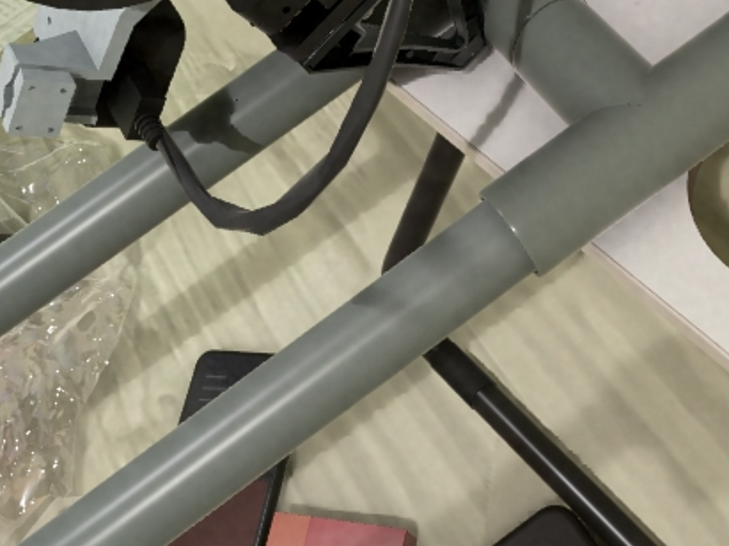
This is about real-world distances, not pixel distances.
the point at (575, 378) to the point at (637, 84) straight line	0.291m
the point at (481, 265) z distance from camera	0.316m
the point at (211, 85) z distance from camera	0.782m
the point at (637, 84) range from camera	0.318m
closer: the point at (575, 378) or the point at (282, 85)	the point at (282, 85)
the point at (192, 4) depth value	0.830m
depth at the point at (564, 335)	0.597m
